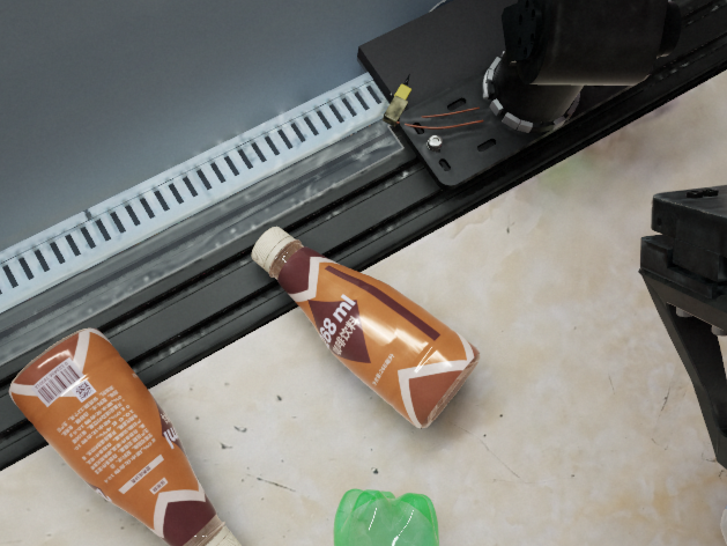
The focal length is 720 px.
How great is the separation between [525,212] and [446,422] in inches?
6.51

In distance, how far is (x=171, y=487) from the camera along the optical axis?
40.6cm

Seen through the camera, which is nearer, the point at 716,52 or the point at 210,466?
the point at 210,466

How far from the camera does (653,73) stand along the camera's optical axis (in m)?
0.587

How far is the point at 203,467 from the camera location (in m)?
0.452

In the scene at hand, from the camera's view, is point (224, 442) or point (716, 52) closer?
point (224, 442)

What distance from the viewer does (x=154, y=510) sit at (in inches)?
15.87

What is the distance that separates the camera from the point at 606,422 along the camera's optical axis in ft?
1.594

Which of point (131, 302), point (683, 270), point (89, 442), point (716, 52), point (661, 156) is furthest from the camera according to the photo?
point (716, 52)

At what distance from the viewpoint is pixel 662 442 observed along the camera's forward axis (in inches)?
19.11

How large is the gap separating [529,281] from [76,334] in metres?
0.301

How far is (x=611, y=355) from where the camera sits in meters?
0.501

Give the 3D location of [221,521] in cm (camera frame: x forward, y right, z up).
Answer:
(44.3, -8.8, -15.3)

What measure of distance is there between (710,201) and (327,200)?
304mm

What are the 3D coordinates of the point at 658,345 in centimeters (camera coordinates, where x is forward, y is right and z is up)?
(50.6, 20.7, -5.1)

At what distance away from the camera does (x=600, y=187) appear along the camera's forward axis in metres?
0.540

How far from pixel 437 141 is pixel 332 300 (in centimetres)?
14.8
